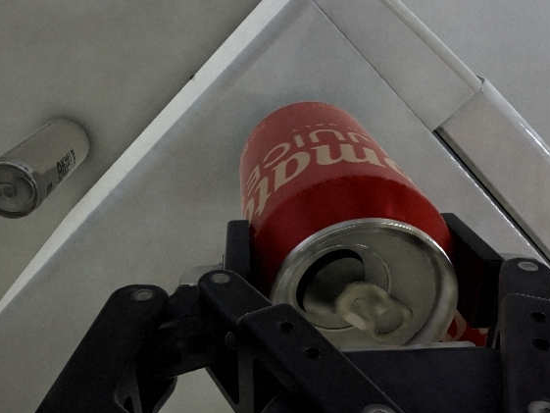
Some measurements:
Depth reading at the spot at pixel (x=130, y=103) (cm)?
Its depth is about 55.5 cm.
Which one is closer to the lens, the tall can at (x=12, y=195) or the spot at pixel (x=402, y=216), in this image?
The nearer one is the spot at pixel (x=402, y=216).
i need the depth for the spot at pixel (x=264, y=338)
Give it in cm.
It's roughly 9.2 cm from the lens.
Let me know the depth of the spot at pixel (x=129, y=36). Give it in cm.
That's 52.7 cm.
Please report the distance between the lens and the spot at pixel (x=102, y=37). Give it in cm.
Maybe 52.5 cm.
